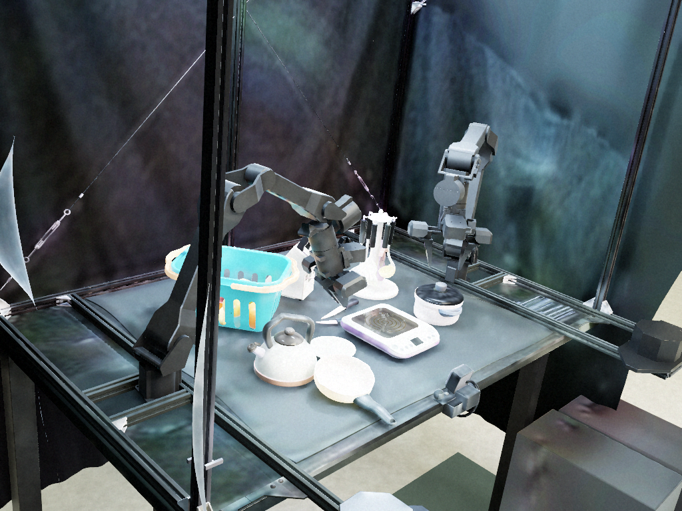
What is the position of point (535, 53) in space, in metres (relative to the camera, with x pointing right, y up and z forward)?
(0.496, 0.517, 1.778)

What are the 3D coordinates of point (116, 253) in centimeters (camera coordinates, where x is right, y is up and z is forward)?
(-51.8, 0.4, 160.1)

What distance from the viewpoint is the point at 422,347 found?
145.7 centimetres

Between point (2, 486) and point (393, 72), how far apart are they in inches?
59.26

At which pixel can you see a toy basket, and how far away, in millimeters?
(267,299), 1438 millimeters

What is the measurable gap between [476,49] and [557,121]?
0.298 m

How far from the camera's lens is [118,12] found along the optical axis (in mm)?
1420

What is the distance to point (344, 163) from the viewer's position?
6.720 ft

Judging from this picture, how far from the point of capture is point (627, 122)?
1635 millimetres

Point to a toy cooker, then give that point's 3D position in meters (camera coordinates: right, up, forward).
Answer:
(391, 331), at (0.109, -0.163, 1.484)

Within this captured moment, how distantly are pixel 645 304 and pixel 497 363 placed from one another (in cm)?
49.9

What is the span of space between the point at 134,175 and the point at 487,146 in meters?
0.858

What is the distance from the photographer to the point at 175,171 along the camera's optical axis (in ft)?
5.387

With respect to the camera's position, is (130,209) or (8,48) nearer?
(8,48)

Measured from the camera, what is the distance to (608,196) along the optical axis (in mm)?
1700

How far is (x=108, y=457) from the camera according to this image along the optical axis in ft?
3.590

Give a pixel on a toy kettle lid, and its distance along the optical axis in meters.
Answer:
(293, 337), 1.316 meters

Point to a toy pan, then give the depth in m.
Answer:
(338, 382), 1.313 m

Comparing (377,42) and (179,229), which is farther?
(377,42)

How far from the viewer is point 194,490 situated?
93.2 centimetres

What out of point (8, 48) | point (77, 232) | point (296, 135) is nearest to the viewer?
point (8, 48)
